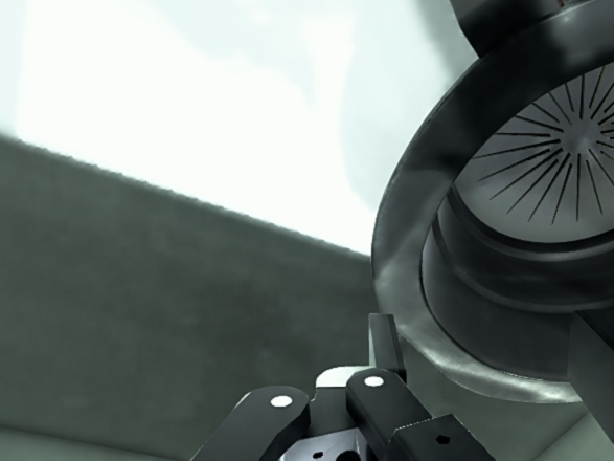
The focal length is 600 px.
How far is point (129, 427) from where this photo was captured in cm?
41.5

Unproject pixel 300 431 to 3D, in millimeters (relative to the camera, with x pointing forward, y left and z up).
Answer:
(111, 1, -37)

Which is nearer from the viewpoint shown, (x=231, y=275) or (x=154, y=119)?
(x=154, y=119)

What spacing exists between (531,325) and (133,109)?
201 millimetres

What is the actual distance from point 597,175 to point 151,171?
20.8 centimetres

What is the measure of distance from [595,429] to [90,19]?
1.236 ft

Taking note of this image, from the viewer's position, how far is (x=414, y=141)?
0.586 feet

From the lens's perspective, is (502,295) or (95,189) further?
(95,189)

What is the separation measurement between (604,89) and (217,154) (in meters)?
0.171

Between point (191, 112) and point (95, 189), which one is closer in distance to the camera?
point (191, 112)

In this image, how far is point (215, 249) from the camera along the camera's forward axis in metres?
0.316

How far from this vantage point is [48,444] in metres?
0.418

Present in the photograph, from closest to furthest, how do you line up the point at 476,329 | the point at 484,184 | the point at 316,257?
the point at 476,329 → the point at 484,184 → the point at 316,257

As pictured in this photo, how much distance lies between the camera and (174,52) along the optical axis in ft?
0.833

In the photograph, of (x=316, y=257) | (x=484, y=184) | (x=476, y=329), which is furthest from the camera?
(x=316, y=257)

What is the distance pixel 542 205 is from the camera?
0.932 ft

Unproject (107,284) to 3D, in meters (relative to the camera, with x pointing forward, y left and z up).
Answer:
(0.334, 0.104, -0.029)

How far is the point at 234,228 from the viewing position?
307mm

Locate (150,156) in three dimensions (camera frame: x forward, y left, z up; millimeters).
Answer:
(284, 69, 32)

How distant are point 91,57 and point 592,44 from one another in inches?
7.47

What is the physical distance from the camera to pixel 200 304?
1.118 feet

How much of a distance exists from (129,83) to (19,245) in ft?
0.368

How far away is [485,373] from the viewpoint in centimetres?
24.9
